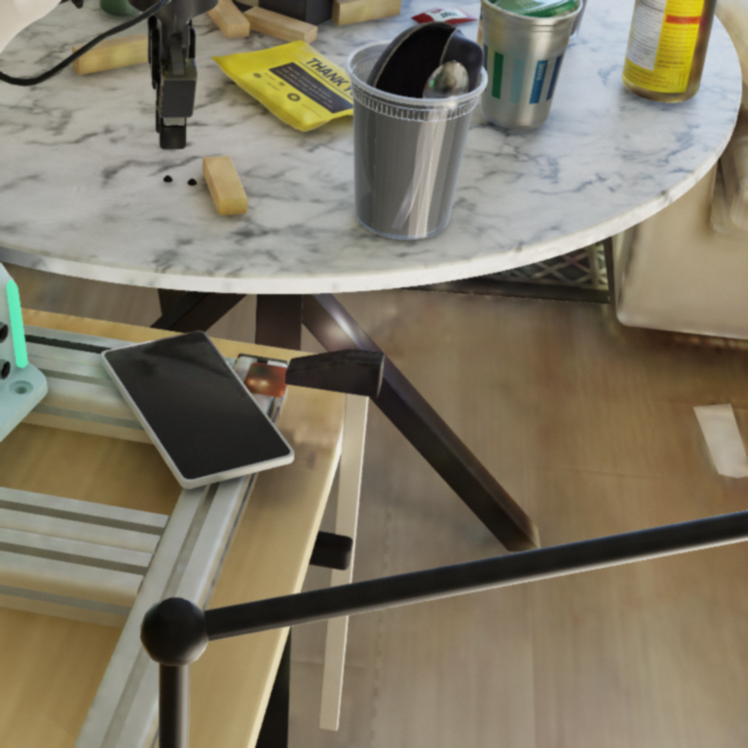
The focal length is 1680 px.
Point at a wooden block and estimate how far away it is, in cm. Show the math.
Pixel: (220, 176)
Edge pixels: (209, 190), (239, 179)
Span in the image = sqrt((239 - 209)^2 + (190 - 179)^2) = 32 px
True span ≈ 2.7 cm
Depth = focal length * true span / span in the image = 1680 * 2.7 / 32 = 141.8 cm
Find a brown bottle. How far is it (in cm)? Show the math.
Pixel: (664, 43)
Edge pixels: (628, 40), (706, 54)
Span in the image = sqrt((706 - 628)^2 + (54 - 40)^2) = 79 px
True span ≈ 7.6 cm
Depth = focal length * true span / span in the image = 1680 * 7.6 / 79 = 161.6 cm
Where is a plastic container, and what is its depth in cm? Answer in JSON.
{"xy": [413, 184], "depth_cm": 134.7}
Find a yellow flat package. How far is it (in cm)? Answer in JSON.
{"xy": [317, 80], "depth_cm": 157.9}
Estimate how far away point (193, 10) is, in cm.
131.0
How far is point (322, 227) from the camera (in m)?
1.391
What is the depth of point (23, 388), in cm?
115.8
